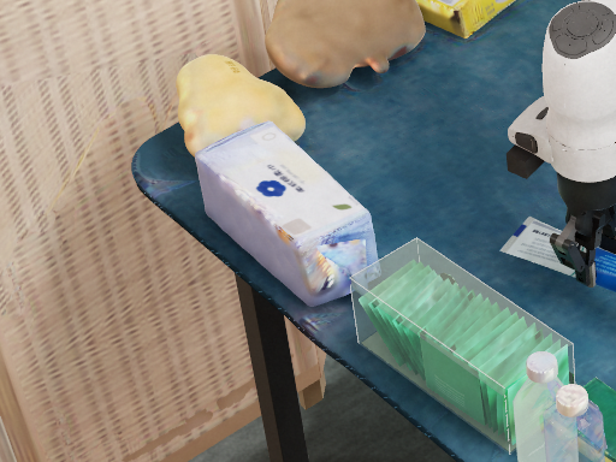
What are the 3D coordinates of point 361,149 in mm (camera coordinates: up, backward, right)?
(99, -2818, 65)

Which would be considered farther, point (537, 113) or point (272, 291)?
point (272, 291)

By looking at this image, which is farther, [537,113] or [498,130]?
[498,130]

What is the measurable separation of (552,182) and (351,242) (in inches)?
11.92

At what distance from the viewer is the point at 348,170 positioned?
9.166ft

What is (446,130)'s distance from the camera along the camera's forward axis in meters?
2.826

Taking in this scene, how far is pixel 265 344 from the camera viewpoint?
298.9 cm

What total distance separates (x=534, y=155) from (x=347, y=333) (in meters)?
0.315

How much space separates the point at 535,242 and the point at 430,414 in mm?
239

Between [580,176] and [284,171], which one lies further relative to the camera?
[284,171]

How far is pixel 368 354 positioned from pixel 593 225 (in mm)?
295

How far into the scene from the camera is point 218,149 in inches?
106.11

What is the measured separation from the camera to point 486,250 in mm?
2665

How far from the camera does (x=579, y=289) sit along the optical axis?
8.539 feet

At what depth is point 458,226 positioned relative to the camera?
2.699 meters

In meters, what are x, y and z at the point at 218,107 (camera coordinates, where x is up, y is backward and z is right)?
(0.148, -2.778, -0.108)

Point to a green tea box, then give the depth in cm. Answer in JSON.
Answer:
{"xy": [443, 304], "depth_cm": 246.9}

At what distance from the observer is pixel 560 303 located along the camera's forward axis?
101.95 inches
